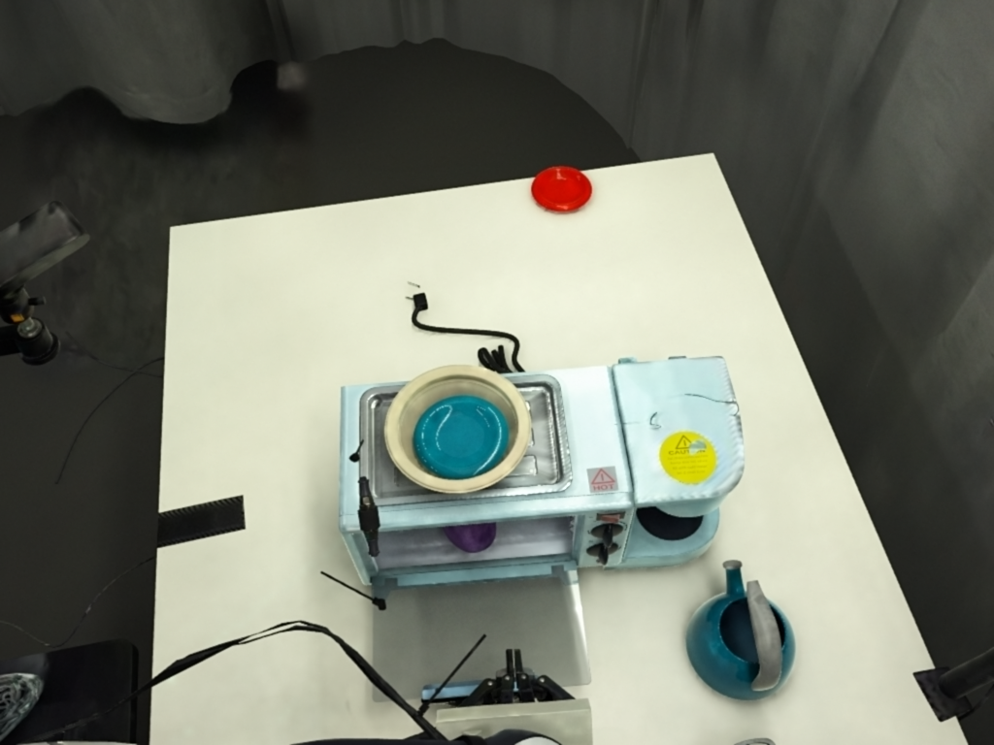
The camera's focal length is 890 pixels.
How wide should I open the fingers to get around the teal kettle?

Looks like 0.122 m.

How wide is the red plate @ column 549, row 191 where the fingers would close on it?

roughly 0.099 m

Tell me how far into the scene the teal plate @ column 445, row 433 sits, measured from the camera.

Looks like 0.991 m.

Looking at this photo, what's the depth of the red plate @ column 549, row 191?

Looks like 1.467 m.

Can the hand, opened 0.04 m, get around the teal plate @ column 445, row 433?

no

